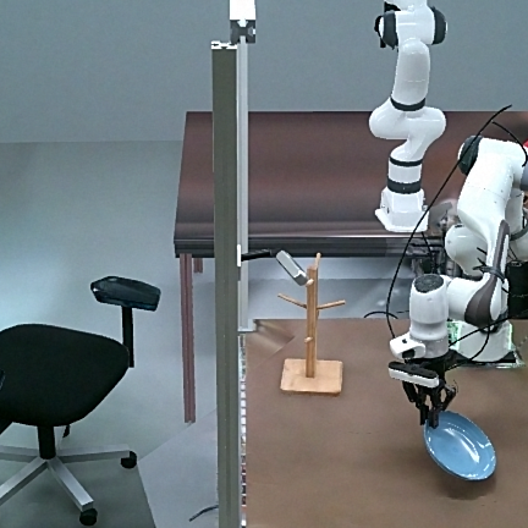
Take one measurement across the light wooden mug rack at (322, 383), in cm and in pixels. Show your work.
Real size ≈ 35.4 cm
Opposite edges: (307, 394), (313, 265)
Size in the image = √((313 − 307)² + (394 − 265)²) = 129 px
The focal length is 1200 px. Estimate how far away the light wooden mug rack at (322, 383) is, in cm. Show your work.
Distance from the camera = focal length × real size ÷ size in the image = 1200 × 35.4 ÷ 129 = 329.3 cm
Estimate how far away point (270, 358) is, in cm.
334.1
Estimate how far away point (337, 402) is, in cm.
315.1
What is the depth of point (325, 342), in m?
3.423
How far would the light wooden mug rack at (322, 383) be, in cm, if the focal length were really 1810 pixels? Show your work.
Distance from the camera = focal length × real size ÷ size in the image = 1810 × 35.4 ÷ 129 = 496.7 cm
